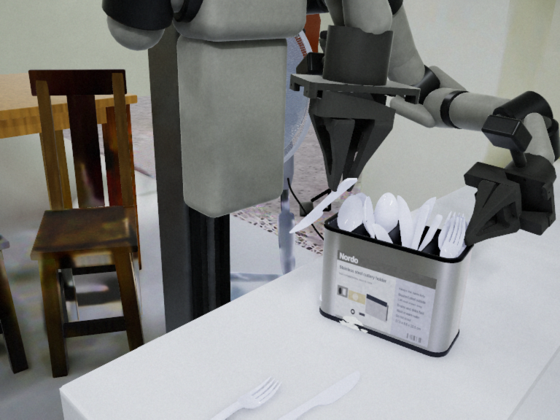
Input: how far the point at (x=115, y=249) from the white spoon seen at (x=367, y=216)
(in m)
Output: My estimate is 1.04 meters.
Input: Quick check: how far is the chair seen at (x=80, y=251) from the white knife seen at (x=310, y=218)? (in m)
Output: ~1.14 meters
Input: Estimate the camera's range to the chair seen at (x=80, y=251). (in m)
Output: I'd say 1.53 meters.
